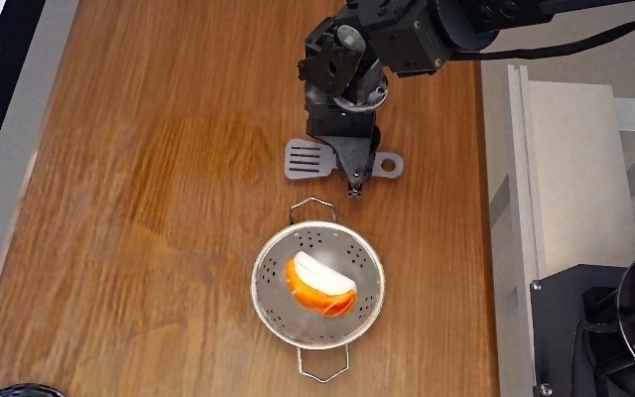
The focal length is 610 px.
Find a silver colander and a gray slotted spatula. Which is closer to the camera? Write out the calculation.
Silver colander: pixel (307, 321), depth: about 45.6 cm
Gray slotted spatula: pixel (324, 166), depth: about 50.7 cm
Comparison: 45.6 < 50.7
Closer to the camera: silver colander
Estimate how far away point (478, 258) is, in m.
0.491
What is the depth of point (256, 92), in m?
0.560
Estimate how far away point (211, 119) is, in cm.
54.8
